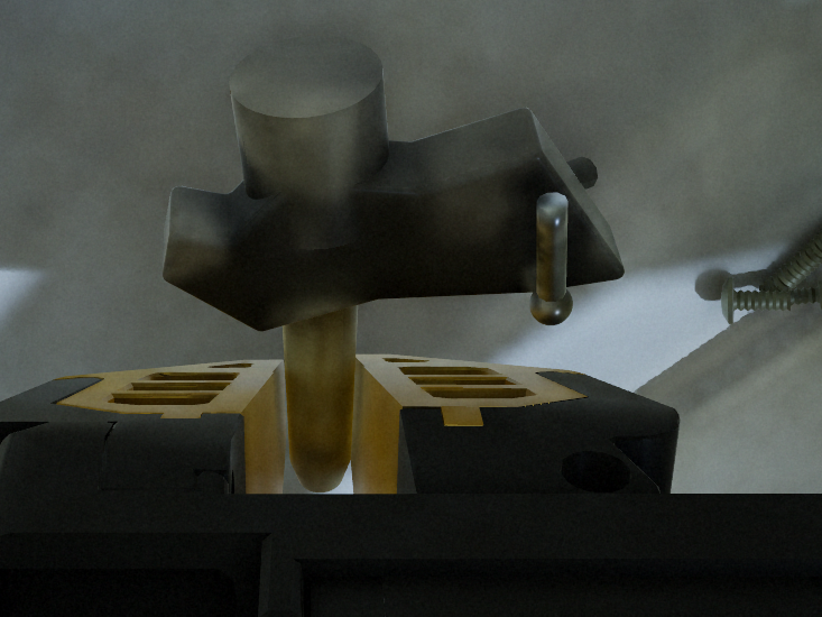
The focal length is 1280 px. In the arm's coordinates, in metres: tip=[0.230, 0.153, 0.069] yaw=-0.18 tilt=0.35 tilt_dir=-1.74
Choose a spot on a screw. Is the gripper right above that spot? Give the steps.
Screw: pixel (730, 305)
Going straight down, the gripper lands at: (319, 229)
Offset right in the picture ≈ 0.068 m
Offset up in the picture ≈ -0.010 m
Picture right, in the arm's axes = (cos(yaw), sin(yaw)) = (cos(-0.18), sin(-0.18)) = (0.984, -0.179)
Picture up, in the arm's axes = (-sin(yaw), cos(yaw)) = (0.179, 0.984)
Move = offset right × picture right + offset up × picture up = 0.068 × (0.984, -0.179) + (-0.010) × (0.179, 0.984) = (0.065, -0.022) m
New position = tip + move = (0.230, 0.153) + (0.065, -0.022) = (0.295, 0.131) m
Distance to move = √(0.065² + (-0.022)²) = 0.069 m
Lined up (within 0.02 m)? 0.069 ≥ 0.02, so no
